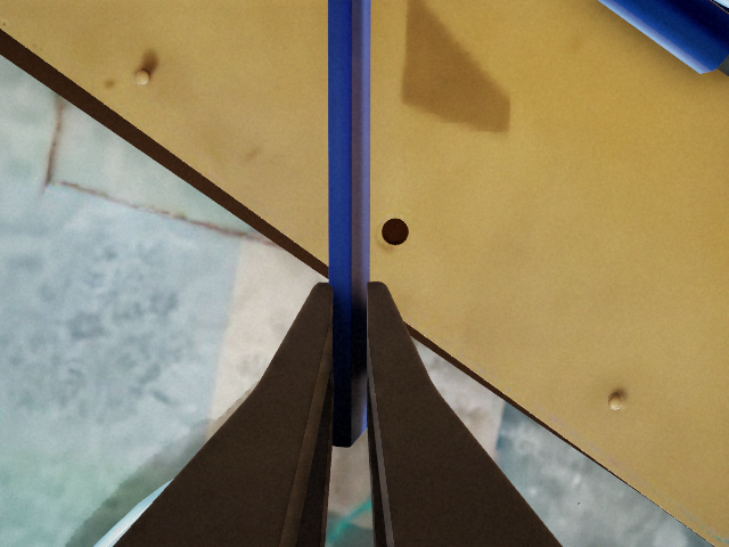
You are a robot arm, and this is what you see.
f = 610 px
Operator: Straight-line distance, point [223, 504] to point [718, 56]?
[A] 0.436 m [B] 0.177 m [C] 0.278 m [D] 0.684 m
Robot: B
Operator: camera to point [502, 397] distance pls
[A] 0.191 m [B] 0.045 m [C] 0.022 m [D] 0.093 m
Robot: A
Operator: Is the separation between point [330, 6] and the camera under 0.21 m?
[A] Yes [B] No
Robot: A
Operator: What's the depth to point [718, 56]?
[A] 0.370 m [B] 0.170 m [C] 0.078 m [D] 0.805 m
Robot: B
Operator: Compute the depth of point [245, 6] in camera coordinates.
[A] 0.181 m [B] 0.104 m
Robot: A
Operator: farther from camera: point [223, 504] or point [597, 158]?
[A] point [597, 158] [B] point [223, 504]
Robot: A
